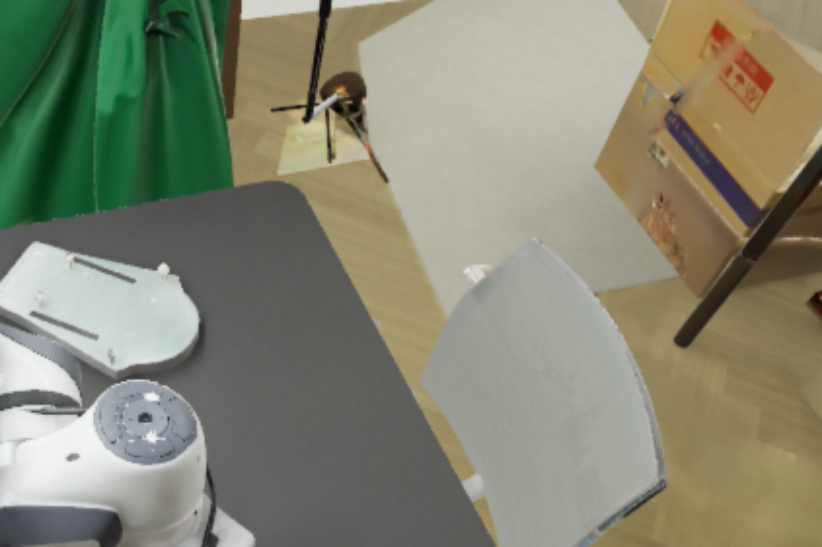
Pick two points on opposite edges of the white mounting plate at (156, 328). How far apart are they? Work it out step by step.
Real size ≈ 28.2 cm
Opposite edges: (21, 256), (190, 350)
Size in the image = √((190 - 21)² + (350 - 256)²) = 193 px
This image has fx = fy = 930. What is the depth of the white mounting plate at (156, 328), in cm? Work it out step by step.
Distance = focal length × real size / size in the image = 930 × 28.2 / 193 = 135.9 cm
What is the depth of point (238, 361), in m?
1.29
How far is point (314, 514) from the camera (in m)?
1.17
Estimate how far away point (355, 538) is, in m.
1.16
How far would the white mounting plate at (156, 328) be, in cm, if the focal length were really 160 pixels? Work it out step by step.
Distance = focal length × real size / size in the image = 160 × 28.2 / 193 = 23.4 cm
